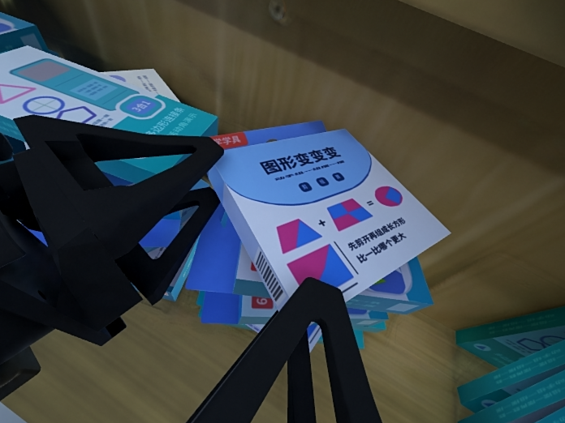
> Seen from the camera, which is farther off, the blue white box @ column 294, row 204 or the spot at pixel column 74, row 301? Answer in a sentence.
The blue white box @ column 294, row 204 is further.
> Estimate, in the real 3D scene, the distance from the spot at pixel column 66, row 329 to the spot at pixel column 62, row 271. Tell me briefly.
About 3.5cm, straight-line.
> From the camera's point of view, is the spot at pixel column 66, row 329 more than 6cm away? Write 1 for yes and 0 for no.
1
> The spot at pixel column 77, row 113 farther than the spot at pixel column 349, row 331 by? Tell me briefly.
8.1cm.
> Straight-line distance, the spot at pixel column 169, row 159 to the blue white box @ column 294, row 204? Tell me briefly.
Around 9.0cm.
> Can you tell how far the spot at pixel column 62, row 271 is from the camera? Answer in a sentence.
It's 7.5cm away.
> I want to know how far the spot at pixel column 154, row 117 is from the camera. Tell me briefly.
17.5cm or so.
